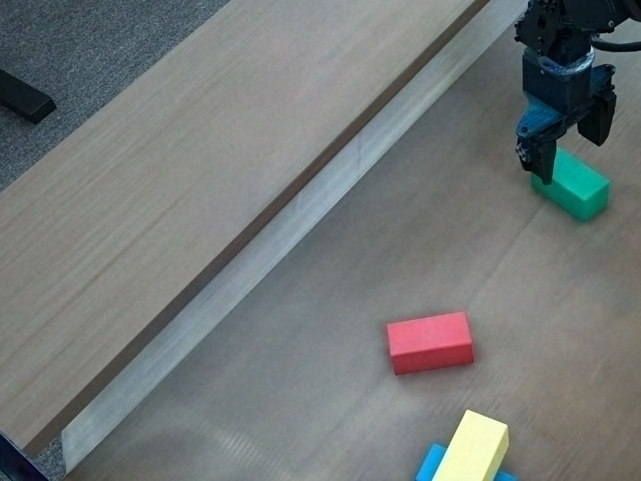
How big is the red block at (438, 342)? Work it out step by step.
Real span ≈ 6.1 cm
Edges: (389, 350), (470, 337)
Span in the image = √((470 - 389)² + (350 - 337)²) = 82 px
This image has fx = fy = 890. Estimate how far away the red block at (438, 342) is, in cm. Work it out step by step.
Distance = focal length × real span / span in the image = 890 × 6.1 / 82 = 66.2 cm
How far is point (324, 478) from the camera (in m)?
0.64
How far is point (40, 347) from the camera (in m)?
0.60
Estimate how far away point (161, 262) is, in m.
0.63
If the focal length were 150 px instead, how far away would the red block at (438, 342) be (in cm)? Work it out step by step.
Distance = focal length × real span / span in the image = 150 × 6.1 / 82 = 11.2 cm
